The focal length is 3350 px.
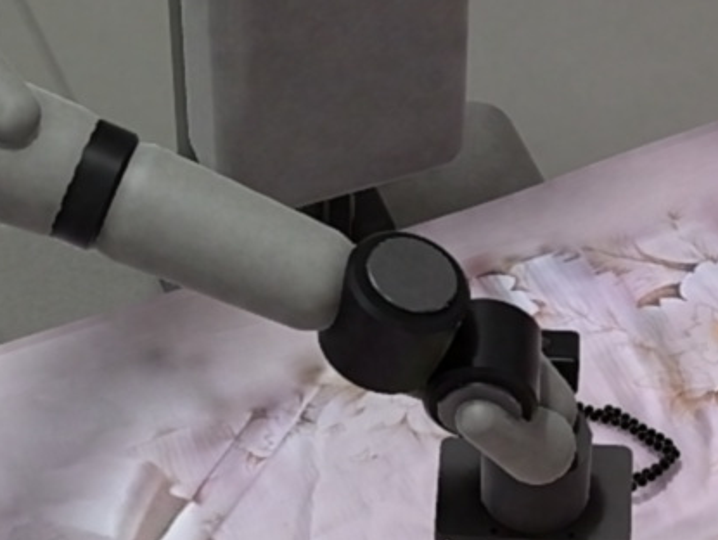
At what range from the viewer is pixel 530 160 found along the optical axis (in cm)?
255.6

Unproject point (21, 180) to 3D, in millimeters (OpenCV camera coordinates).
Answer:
(-164, -43, 1621)

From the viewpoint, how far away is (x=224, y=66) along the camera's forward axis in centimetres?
203.4

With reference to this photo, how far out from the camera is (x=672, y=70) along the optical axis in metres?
2.882

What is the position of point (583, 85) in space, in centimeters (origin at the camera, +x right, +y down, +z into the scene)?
(19.3, -15.8, 287.0)

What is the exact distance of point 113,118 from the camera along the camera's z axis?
2.845 meters

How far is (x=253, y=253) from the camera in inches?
64.20

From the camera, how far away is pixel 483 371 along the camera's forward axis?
5.427 ft

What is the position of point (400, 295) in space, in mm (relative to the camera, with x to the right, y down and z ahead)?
(20, 12, 1627)

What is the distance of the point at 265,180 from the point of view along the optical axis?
211.2 cm

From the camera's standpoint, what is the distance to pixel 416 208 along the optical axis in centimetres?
250.4

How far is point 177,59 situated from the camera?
2.313 meters
